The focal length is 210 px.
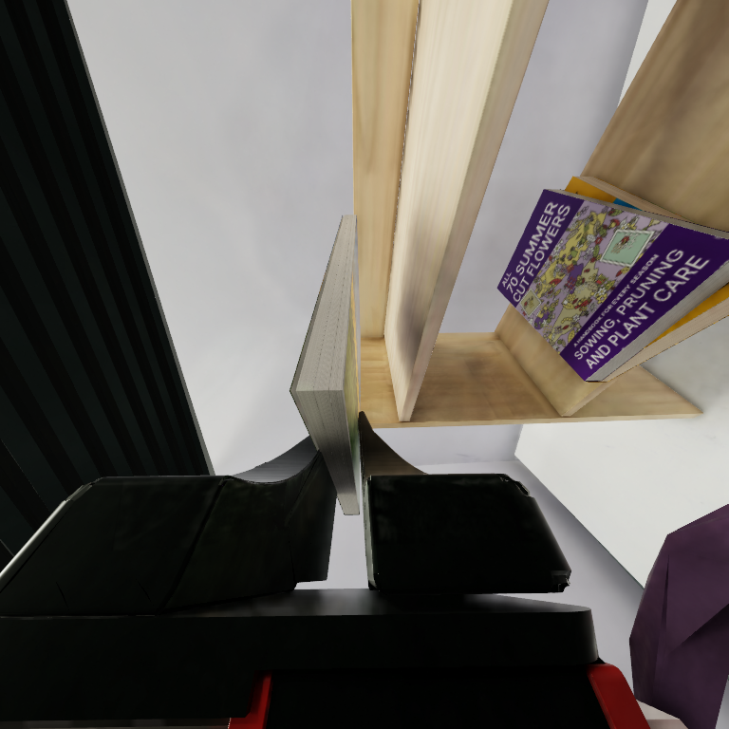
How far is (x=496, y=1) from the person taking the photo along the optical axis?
0.08 m

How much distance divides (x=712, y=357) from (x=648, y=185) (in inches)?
10.86

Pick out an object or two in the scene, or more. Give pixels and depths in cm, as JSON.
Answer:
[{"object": "purple book", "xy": [608, 290], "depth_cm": 19.7}]

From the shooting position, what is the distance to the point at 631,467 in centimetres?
37.7

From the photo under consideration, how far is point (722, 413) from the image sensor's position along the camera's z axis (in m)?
0.28

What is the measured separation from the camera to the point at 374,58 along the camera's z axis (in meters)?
0.19

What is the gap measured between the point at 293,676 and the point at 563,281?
1.121 feet

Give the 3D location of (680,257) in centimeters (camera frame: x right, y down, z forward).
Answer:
(22.6, -7.6, 15.3)

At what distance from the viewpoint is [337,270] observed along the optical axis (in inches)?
4.16

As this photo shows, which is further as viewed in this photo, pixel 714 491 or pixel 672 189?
pixel 714 491

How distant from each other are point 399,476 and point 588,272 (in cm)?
30.8

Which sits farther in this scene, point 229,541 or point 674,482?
point 674,482

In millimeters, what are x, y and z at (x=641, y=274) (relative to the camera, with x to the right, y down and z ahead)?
(226, -73, 174)

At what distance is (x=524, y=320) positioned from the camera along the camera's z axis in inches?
13.76

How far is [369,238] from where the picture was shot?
0.940 feet

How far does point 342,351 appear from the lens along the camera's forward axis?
2.45 inches

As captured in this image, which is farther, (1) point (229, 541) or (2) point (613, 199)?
(2) point (613, 199)
